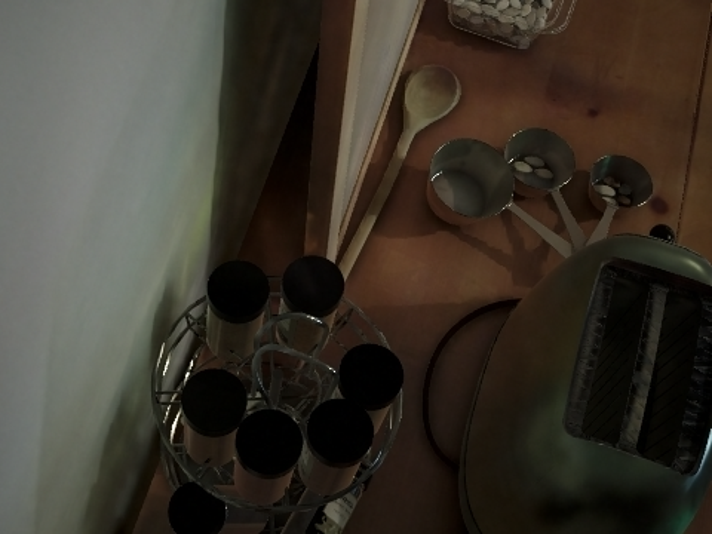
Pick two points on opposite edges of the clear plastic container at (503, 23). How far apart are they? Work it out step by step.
Real size ≈ 12.5 cm
Edge pixels: (452, 23), (568, 23)
Apparent size = 568 - 452 = 116 px
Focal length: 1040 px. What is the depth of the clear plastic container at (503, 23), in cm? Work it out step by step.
Distance = focal length · real size / apparent size = 1040 · 12.5 / 116 = 112.1 cm
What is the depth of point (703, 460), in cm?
72.8
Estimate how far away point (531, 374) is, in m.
0.785
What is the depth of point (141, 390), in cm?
77.9
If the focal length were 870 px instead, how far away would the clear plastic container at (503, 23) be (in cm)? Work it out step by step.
Distance = focal length · real size / apparent size = 870 · 12.5 / 116 = 93.8 cm
